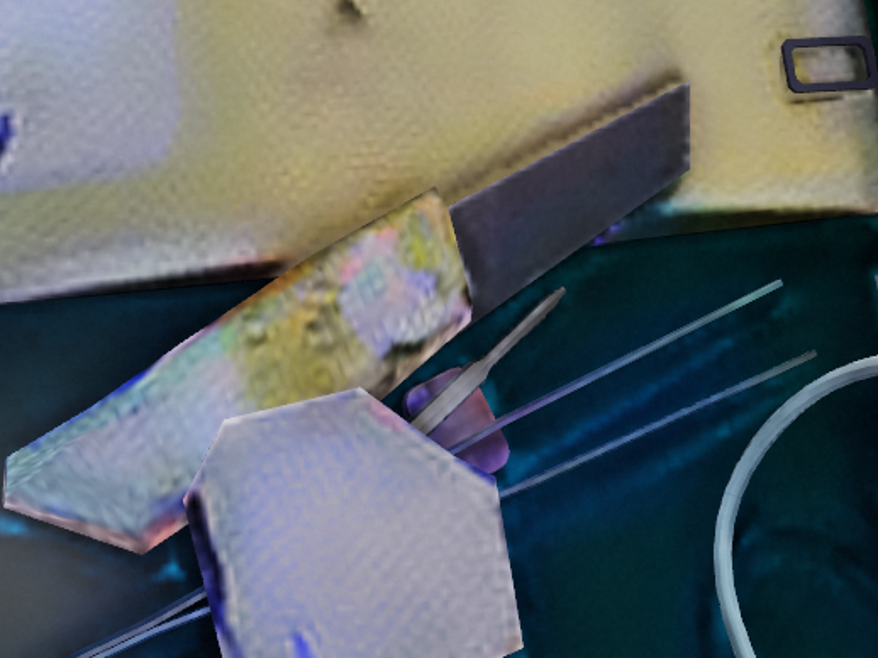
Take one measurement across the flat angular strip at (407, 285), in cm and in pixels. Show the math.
Real span ≈ 12.1 cm
Endpoints: (50, 523), (689, 99)
Apparent span = √((689 − 50)² + (523 − 99)²) = 767 px
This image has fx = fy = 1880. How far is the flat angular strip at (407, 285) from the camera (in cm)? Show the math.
Depth = focal length × real span / apparent span = 1880 × 12.1 / 767 = 29.7 cm
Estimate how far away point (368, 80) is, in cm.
29.4
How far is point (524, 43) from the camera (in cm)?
30.2
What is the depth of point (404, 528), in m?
0.271
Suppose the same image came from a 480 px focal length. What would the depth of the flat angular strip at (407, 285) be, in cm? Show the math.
Depth = focal length × real span / apparent span = 480 × 12.1 / 767 = 7.6 cm
